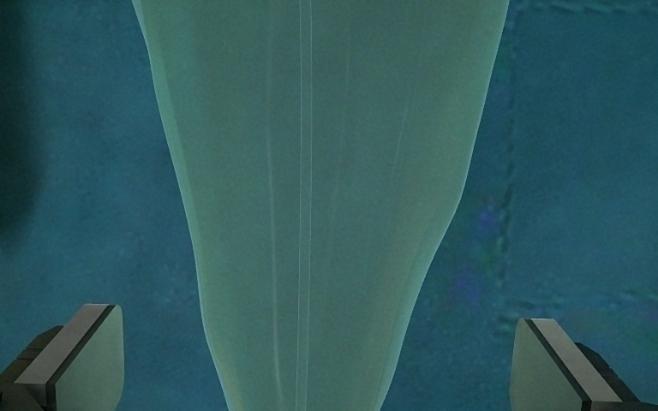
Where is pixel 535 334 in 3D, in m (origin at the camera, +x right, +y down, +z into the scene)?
(0.041, 0.026, 0.135)

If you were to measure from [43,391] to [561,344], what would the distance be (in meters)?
0.09

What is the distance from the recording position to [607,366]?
0.13 m

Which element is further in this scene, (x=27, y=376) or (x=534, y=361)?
(x=534, y=361)

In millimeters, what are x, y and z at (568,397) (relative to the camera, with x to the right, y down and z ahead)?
(41, 33, 117)

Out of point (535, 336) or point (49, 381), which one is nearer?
point (49, 381)

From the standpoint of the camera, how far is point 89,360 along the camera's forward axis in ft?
0.41

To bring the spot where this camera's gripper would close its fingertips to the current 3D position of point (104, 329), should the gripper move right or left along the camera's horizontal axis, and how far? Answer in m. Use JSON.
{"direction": "left", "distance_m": 0.042}

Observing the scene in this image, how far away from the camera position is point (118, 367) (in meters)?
0.14

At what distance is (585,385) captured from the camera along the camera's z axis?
11.6 centimetres

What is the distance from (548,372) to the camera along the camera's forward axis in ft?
0.42

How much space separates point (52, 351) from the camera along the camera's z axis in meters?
0.12

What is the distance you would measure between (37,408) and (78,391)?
0.02 m

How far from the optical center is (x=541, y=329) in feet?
0.45

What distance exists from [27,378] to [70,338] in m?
0.01

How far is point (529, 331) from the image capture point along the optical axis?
139 millimetres

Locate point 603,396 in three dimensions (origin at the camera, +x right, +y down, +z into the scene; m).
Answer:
(0.045, 0.032, 0.112)

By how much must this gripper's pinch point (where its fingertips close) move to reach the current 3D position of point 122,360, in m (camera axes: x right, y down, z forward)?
(-0.043, 0.003, -0.006)

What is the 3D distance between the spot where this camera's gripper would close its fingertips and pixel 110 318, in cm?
4.6

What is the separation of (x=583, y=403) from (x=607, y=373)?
0.02m

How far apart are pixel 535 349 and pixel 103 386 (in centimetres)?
8.6

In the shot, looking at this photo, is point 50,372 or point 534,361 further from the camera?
point 534,361

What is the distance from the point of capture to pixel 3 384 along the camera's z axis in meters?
0.11
